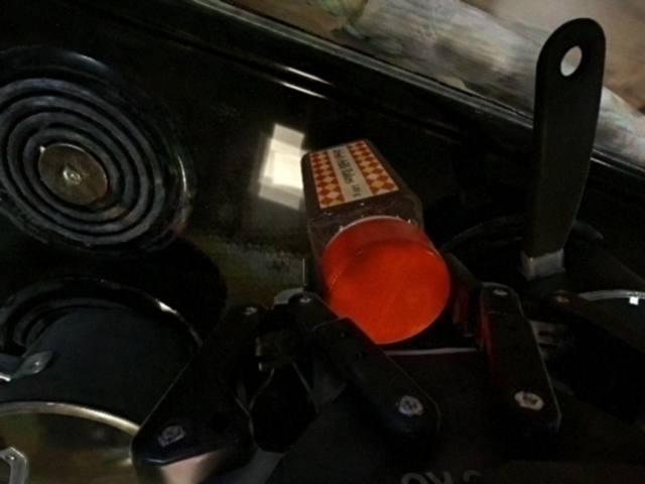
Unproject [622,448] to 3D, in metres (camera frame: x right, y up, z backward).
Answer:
(0.060, -0.041, -0.071)

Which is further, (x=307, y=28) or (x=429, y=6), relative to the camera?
(x=307, y=28)

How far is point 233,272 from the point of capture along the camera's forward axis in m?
0.37

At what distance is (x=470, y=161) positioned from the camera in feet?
1.03

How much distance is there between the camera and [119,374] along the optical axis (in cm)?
30.9

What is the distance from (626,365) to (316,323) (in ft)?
0.29

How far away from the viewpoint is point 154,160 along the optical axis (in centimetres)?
28.8

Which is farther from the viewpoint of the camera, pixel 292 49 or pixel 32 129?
pixel 32 129

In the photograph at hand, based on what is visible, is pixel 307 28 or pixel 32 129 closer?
pixel 32 129

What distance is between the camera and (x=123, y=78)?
266mm

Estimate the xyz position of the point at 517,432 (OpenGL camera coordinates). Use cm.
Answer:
(3.9, -3.8, -7.1)

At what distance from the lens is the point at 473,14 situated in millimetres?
305

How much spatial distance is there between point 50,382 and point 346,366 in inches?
12.30

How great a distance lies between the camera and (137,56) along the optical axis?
0.26 m

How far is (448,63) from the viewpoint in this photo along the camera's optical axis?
13.84 inches

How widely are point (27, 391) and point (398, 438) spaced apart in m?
0.33

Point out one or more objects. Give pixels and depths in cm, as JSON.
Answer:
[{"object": "red capped spice jar", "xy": [363, 194], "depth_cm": 17.6}, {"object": "stove burner coil", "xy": [60, 314], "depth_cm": 37.3}]

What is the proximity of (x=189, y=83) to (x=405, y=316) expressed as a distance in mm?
240
